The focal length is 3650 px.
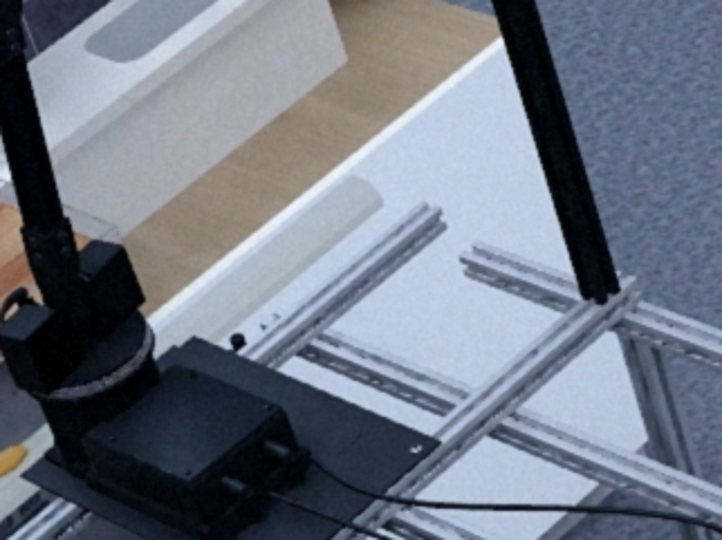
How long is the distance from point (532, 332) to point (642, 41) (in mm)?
806

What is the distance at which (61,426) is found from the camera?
2.464 m

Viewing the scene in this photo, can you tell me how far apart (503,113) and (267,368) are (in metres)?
0.578

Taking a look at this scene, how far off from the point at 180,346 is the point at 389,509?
25.9 centimetres

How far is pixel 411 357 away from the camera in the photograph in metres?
3.048

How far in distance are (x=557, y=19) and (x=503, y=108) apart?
931 mm

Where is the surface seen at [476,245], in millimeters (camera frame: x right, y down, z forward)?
(83, -18, 2625)

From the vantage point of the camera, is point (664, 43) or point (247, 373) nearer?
point (247, 373)

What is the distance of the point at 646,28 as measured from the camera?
153.37 inches

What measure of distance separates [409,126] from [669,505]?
2.273 feet

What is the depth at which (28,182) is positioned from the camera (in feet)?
7.758

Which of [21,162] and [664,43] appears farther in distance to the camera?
[664,43]

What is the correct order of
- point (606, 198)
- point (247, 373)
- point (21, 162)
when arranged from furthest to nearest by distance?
point (606, 198), point (247, 373), point (21, 162)

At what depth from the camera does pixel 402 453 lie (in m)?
2.415

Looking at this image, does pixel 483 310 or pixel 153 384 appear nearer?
pixel 153 384

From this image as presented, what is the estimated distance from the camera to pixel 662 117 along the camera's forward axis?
375.1cm

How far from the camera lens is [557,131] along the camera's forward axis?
2.411 meters

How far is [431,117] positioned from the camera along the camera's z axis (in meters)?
2.988

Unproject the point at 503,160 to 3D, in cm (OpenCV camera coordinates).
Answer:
(11.9, -9.2, 306.0)

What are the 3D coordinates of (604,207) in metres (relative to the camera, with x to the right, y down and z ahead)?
(0.243, -0.063, 3.652)

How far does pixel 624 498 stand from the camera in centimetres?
328.0

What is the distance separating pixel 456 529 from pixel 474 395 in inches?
4.33

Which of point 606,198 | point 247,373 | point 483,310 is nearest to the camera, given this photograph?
point 247,373
